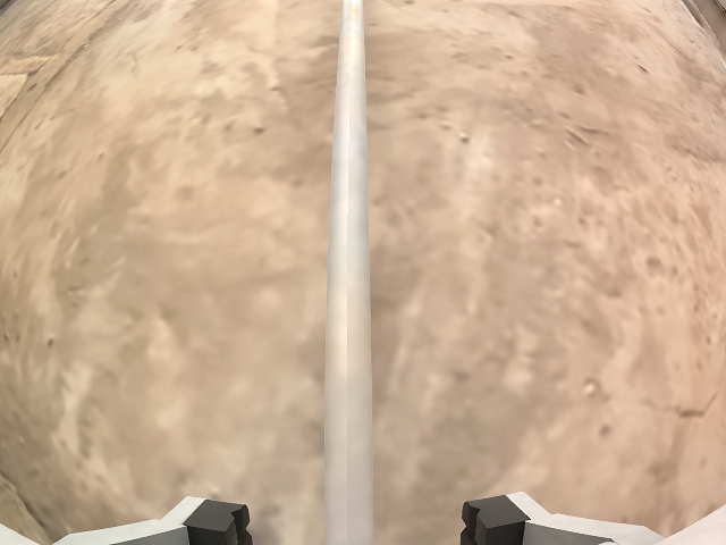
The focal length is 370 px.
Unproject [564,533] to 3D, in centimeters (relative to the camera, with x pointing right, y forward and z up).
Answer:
(3.7, 5.0, -4.8)

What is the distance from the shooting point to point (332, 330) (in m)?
0.088

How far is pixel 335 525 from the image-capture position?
6.9 centimetres

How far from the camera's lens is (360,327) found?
0.288ft

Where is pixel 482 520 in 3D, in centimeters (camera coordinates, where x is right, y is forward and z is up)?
(2.4, 6.1, -5.0)

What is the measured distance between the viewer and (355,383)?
0.082 metres

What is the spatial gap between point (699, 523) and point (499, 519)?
40 mm

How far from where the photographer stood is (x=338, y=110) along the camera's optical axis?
11.9cm

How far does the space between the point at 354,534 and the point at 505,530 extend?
32 millimetres

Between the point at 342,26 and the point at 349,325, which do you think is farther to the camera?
the point at 342,26

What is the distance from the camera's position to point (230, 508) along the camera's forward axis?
67 mm

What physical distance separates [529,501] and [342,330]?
2.33 inches

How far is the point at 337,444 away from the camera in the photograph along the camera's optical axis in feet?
0.250

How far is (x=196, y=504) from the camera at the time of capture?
0.066 meters

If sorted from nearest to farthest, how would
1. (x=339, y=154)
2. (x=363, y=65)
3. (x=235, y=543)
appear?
(x=235, y=543) → (x=339, y=154) → (x=363, y=65)

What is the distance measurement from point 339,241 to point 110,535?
0.085 metres

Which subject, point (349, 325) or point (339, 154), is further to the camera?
point (339, 154)
